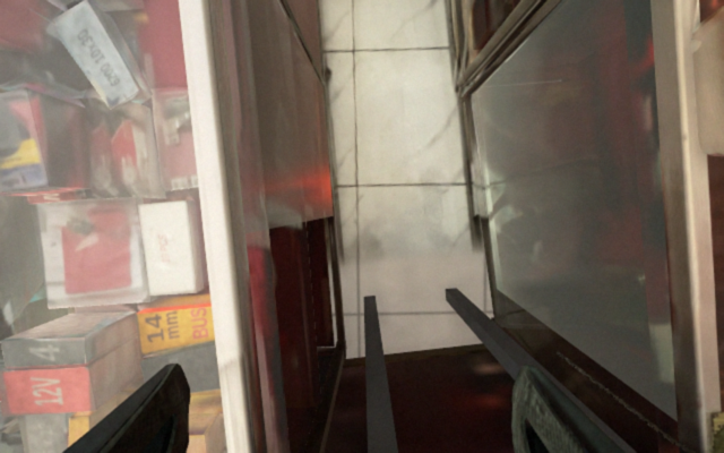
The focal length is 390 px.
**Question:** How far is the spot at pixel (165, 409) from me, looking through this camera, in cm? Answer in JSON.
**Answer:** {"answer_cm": 9.4}

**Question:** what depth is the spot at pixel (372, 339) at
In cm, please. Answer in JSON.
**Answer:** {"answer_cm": 97.2}

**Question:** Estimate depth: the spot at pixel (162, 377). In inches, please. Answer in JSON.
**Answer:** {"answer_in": 3.8}

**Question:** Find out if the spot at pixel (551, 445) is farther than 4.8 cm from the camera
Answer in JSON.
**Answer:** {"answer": true}

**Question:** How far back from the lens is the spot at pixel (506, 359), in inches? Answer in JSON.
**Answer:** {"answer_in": 32.4}

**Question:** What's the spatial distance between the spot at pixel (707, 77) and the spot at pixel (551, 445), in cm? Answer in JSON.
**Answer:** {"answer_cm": 52.5}

